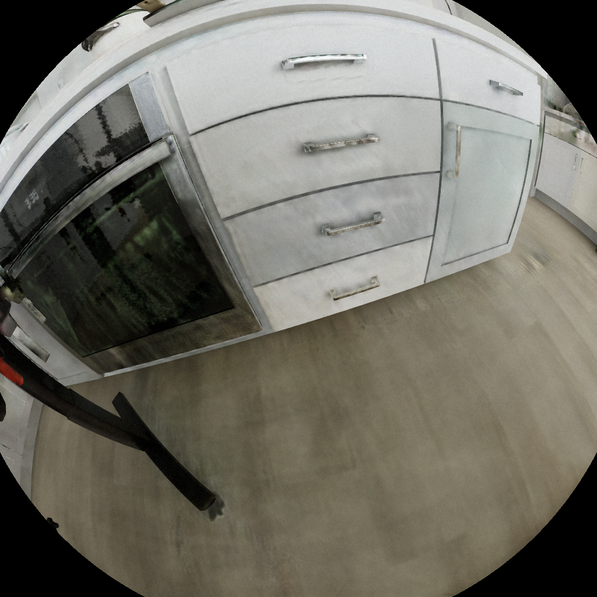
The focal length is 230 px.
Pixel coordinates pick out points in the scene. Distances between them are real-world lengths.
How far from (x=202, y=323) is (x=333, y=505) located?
2.025ft

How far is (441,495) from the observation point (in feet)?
1.20

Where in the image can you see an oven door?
[104, 284]

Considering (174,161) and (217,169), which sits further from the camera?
(217,169)

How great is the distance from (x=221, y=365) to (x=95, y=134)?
803 mm

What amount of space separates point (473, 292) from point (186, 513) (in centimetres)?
132.4

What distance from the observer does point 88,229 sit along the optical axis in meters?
0.34

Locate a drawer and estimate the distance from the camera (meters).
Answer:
[322, 50], 0.233 meters

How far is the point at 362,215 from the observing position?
0.50 meters

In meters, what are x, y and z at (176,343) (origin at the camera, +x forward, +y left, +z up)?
(0.638, 0.375, -0.138)

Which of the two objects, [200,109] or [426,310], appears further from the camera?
[426,310]

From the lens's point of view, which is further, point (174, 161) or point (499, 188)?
point (499, 188)

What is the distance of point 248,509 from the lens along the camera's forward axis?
17.53 inches

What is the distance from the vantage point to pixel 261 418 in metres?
0.64

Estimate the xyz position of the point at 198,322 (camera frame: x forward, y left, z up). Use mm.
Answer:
(598, 277, -65)

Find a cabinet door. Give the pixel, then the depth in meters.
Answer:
(484, 148), 0.400 meters

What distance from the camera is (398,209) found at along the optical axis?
500mm

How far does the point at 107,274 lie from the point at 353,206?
0.60 m

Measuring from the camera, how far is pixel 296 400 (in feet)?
2.19

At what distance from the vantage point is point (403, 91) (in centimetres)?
29.7
